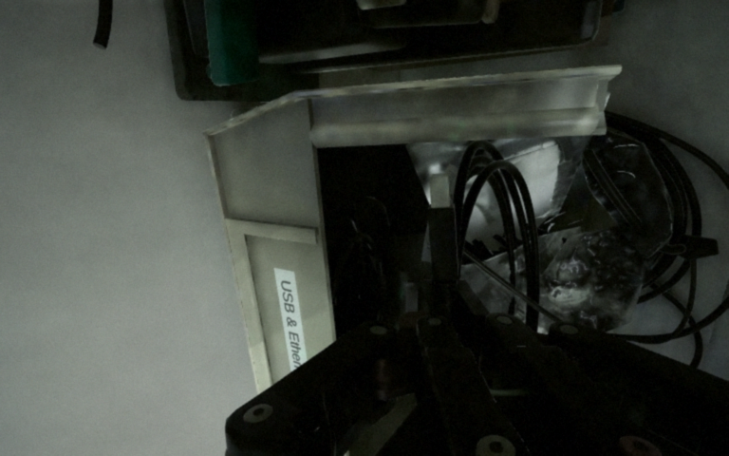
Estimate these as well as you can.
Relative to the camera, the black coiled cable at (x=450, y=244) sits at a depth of 0.139 m.
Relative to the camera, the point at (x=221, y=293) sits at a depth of 0.214 m.
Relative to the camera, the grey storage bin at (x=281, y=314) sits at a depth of 0.170 m.
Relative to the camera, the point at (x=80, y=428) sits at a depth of 0.158 m.
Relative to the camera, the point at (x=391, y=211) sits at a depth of 0.251 m.
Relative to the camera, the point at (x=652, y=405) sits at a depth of 0.094 m.
